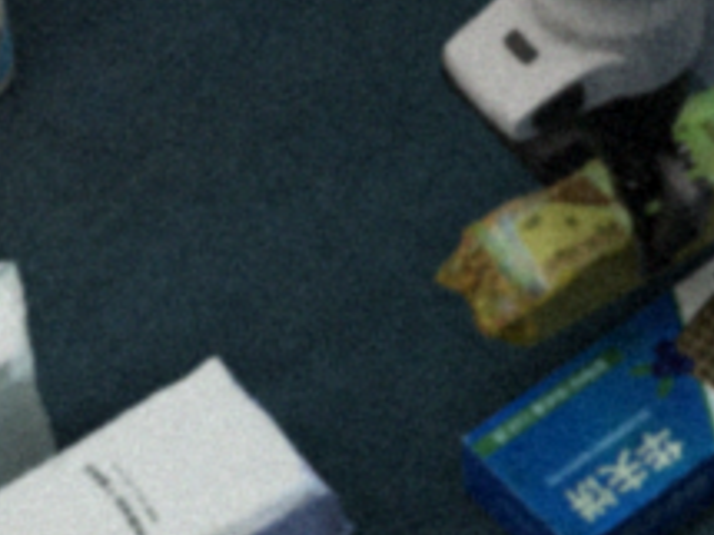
depth reading for pixel x=576, y=387 = 2.6 m
distance camera to pixel x=180, y=257 = 2.7 m
measured depth of pixel x=117, y=141 = 2.8 m
pixel x=290, y=373 ↔ pixel x=639, y=383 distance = 0.2 m
camera depth of pixel x=516, y=476 = 2.6 m
